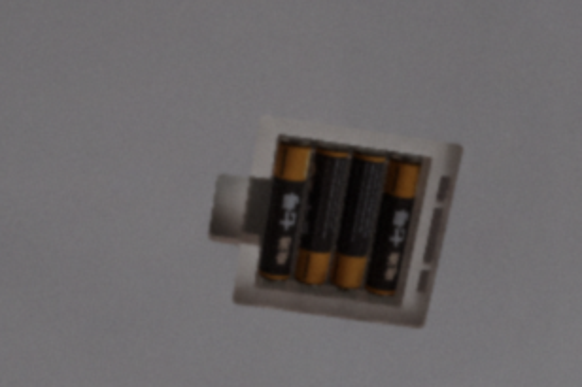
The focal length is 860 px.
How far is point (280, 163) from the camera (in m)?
0.26
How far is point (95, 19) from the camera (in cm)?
23.7
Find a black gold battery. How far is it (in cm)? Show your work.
Pixel: (378, 263)
Endpoints: (378, 296), (406, 157)
Apparent span = √((406 − 378)² + (296 − 157)²) = 142 px
Actual span ≈ 4.5 cm
Depth = focal length × actual span / apparent span = 860 × 4.5 / 142 = 27.3 cm
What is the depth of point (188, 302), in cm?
26.2
